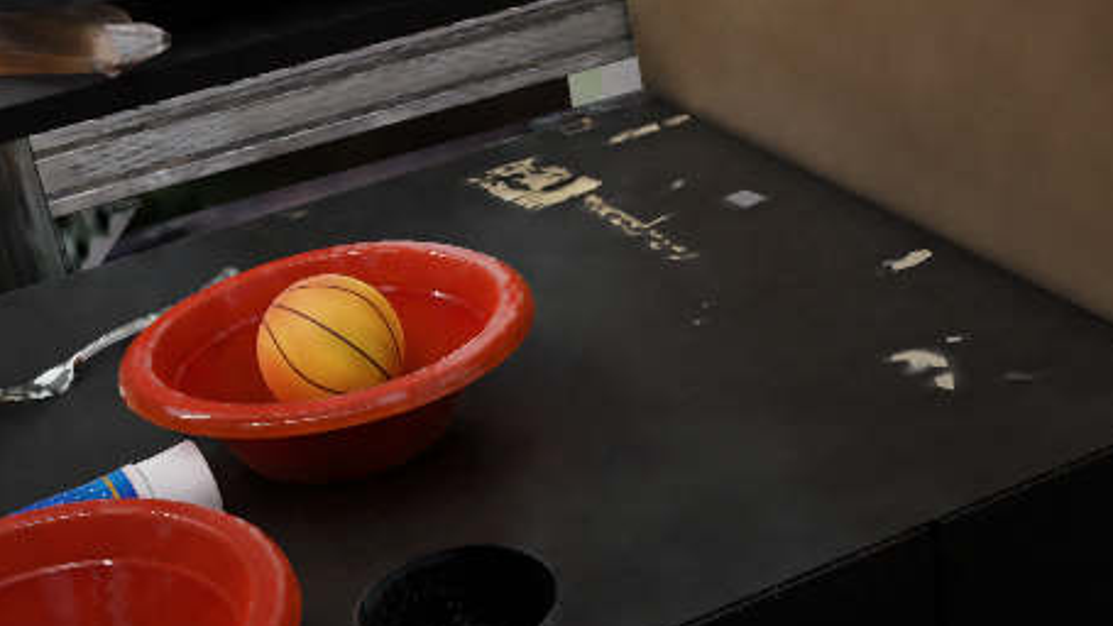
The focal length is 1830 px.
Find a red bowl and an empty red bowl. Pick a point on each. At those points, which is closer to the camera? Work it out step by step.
Red bowl: at (431, 299), depth ≈ 82.0 cm
Empty red bowl: at (25, 612), depth ≈ 65.1 cm
Depths: 65.1 < 82.0
Closer to the camera: empty red bowl
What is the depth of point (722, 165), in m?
1.006
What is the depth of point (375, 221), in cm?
101.0
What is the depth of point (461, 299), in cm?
80.8
